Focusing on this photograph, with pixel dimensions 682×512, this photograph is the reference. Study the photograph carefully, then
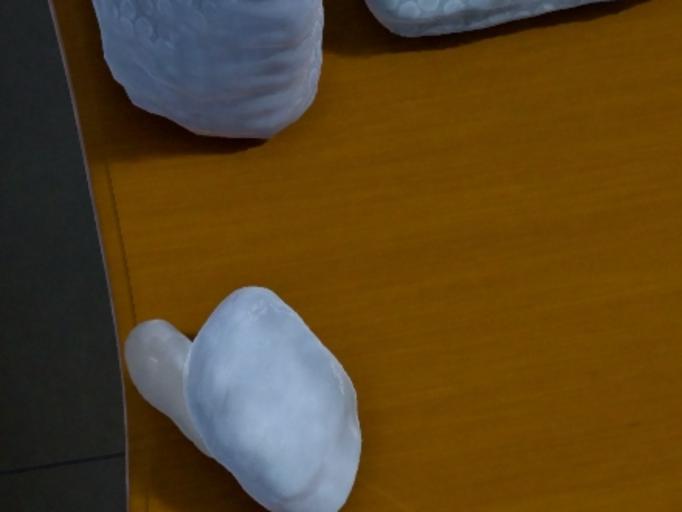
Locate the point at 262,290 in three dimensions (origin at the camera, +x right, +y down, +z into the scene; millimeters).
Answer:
(-30, 13, 1457)

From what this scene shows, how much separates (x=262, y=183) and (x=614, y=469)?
7.42 inches

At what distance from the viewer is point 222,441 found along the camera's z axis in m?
1.435

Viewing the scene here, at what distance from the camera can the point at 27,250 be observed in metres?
2.375

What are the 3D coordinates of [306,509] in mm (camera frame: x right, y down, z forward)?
(-13, 97, 1450)

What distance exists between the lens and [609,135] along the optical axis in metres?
1.548

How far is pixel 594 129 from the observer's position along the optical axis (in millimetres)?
1549

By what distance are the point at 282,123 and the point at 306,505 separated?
0.170 metres

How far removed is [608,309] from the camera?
1.509 metres

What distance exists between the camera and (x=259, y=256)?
151.9 centimetres

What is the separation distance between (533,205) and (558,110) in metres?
0.046

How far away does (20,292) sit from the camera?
2.360m

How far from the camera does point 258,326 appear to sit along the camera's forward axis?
144.3 centimetres

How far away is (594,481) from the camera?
147.2cm

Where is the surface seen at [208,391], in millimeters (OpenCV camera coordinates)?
(-51, 52, 1439)
